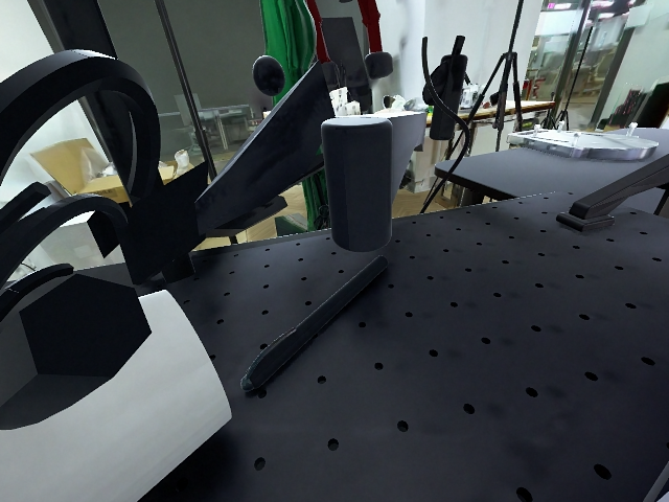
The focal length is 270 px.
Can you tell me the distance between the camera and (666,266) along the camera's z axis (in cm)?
17.9

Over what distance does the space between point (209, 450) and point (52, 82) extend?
0.472 ft

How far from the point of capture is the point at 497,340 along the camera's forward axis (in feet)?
0.474

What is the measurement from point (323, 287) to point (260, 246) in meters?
0.104

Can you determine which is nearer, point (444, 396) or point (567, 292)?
point (444, 396)

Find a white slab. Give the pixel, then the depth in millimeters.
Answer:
[629,151], 508 millimeters

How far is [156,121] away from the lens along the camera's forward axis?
139 mm

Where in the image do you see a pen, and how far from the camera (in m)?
(324, 312), 0.163 m

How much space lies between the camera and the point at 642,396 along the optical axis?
0.113 meters

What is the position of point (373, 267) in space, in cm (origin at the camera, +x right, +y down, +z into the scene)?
(2.9, 1.2, 19.7)

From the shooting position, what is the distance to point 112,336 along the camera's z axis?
28 millimetres

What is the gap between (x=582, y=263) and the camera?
0.191 m

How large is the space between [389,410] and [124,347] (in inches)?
4.72

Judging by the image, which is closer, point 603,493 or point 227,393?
point 603,493

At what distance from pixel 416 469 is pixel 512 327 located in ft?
0.309

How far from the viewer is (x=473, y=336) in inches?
5.85

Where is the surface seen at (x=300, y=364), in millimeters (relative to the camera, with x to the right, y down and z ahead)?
(-19, 62, 145)

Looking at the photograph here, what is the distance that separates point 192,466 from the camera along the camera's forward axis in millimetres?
109
